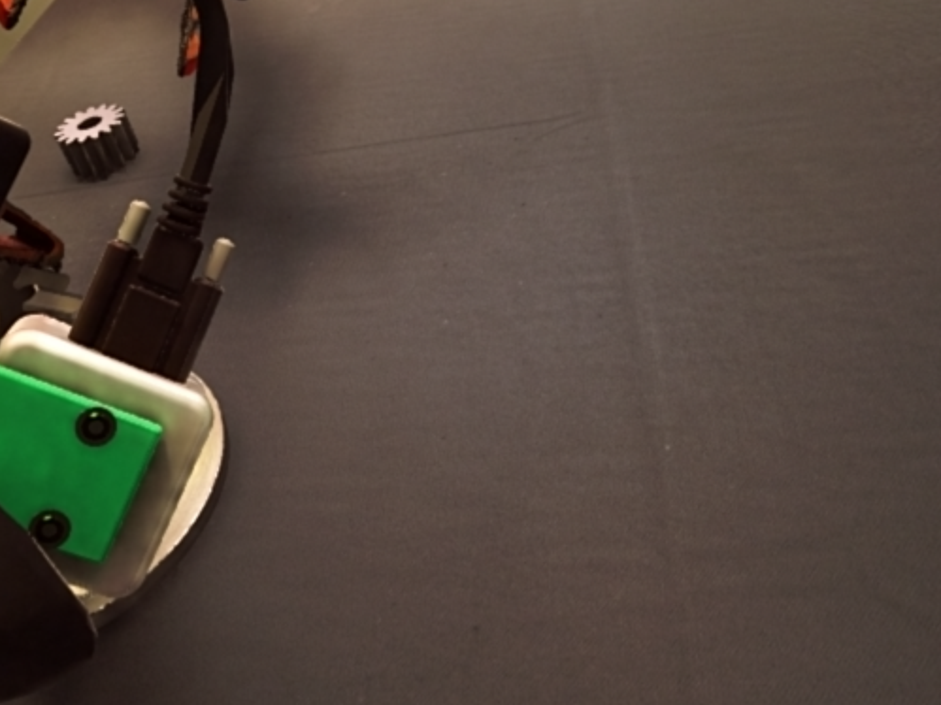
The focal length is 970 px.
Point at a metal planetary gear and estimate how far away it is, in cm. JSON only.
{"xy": [91, 140], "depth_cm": 55.8}
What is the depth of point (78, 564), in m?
0.18
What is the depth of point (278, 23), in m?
0.70
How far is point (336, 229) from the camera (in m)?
0.48
